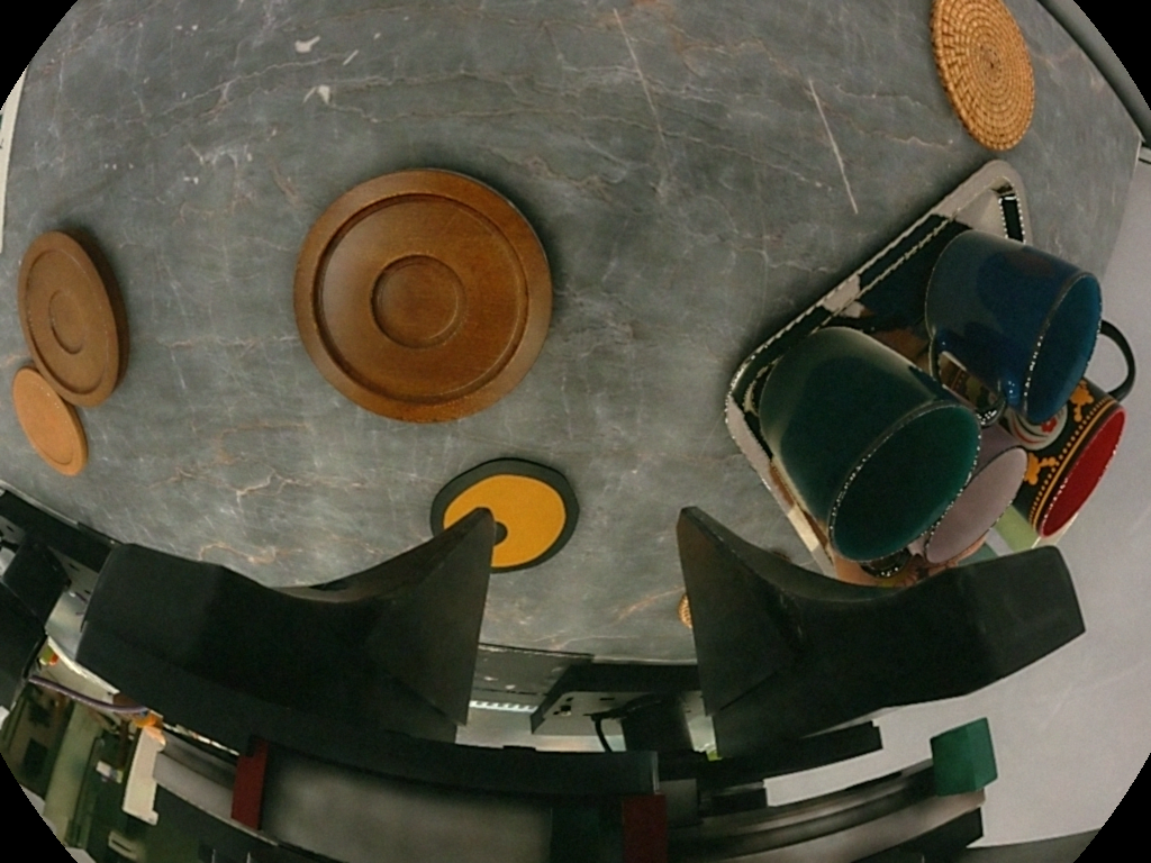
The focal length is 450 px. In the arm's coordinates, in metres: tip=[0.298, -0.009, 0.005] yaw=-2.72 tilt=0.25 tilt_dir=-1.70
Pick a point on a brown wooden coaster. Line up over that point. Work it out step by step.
Brown wooden coaster: pixel (398, 343)
Going straight down, the gripper lands at: (560, 377)
Gap right in the picture ≈ -0.070 m
Gap up in the picture ≈ 0.028 m
Picture right, in the arm's axes = (cos(yaw), sin(yaw)) = (cos(-2.72), sin(-2.72)) = (-0.912, -0.409)
Picture up, in the arm's axes = (-sin(yaw), cos(yaw)) = (0.409, -0.912)
Move = gap right * picture right + gap up * picture up = -0.070 * (-0.912, -0.409) + 0.028 * (0.409, -0.912) = (0.075, 0.003) m
Goal = tip + move = (0.298, -0.009) + (0.075, 0.003) = (0.373, -0.006) m
Length of the move = sqrt(0.075^2 + 0.003^2) = 0.075 m
Lined up before the move (within 0.02 m)? 0.075 >= 0.02, so no
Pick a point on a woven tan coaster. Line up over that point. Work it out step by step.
Woven tan coaster: pixel (981, 128)
Going straight down, the gripper lands at: (560, 377)
Gap right in the picture ≈ 0.236 m
Gap up in the picture ≈ 0.154 m
Picture right, in the arm's axes = (cos(yaw), sin(yaw)) = (cos(-2.72), sin(-2.72)) = (-0.912, -0.409)
Picture up, in the arm's axes = (-sin(yaw), cos(yaw)) = (0.409, -0.912)
Move = gap right * picture right + gap up * picture up = 0.236 * (-0.912, -0.409) + 0.154 * (0.409, -0.912) = (-0.152, -0.237) m
Goal = tip + move = (0.298, -0.009) + (-0.152, -0.237) = (0.146, -0.246) m
Length of the move = sqrt((-0.152)^2 + (-0.237)^2) = 0.282 m
Lined up before the move (within 0.02 m)? 0.282 >= 0.02, so no
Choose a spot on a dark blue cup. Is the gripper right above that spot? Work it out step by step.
Dark blue cup: pixel (990, 287)
Going straight down, the gripper lands at: (560, 377)
Gap right in the picture ≈ 0.208 m
Gap up in the picture ≈ 0.068 m
Picture right, in the arm's axes = (cos(yaw), sin(yaw)) = (cos(-2.72), sin(-2.72)) = (-0.912, -0.409)
Picture up, in the arm's axes = (-sin(yaw), cos(yaw)) = (0.409, -0.912)
Move = gap right * picture right + gap up * picture up = 0.208 * (-0.912, -0.409) + 0.068 * (0.409, -0.912) = (-0.162, -0.147) m
Goal = tip + move = (0.298, -0.009) + (-0.162, -0.147) = (0.136, -0.156) m
Length of the move = sqrt((-0.162)^2 + (-0.147)^2) = 0.219 m
Lined up (within 0.02 m)? 0.219 >= 0.02, so no
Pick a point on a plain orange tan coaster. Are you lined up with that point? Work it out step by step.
Plain orange tan coaster: pixel (62, 433)
Going straight down, the gripper lands at: (560, 377)
Gap right in the picture ≈ -0.350 m
Gap up in the picture ≈ 0.008 m, after correcting for the viewing angle (in raw pixels, the point is below the landing spot)
Picture right, in the arm's axes = (cos(yaw), sin(yaw)) = (cos(-2.72), sin(-2.72)) = (-0.912, -0.409)
Picture up, in the arm's axes = (-sin(yaw), cos(yaw)) = (0.409, -0.912)
Move = gap right * picture right + gap up * picture up = -0.350 * (-0.912, -0.409) + 0.008 * (0.409, -0.912) = (0.322, 0.136) m
Goal = tip + move = (0.298, -0.009) + (0.322, 0.136) = (0.620, 0.127) m
Length of the move = sqrt(0.322^2 + 0.136^2) = 0.350 m
Lined up (within 0.02 m)? 0.350 >= 0.02, so no
